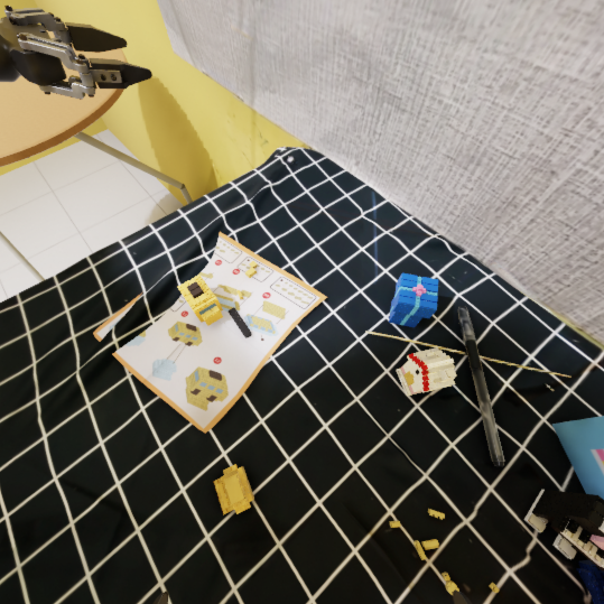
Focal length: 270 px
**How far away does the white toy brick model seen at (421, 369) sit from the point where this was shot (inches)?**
Around 9.0 in

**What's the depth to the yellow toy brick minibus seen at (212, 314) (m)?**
Around 0.281 m

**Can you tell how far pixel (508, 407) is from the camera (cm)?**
Around 25.1 cm

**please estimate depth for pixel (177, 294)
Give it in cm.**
Around 31.4 cm

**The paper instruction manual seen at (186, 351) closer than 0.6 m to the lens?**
Yes

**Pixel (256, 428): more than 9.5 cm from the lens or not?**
Yes

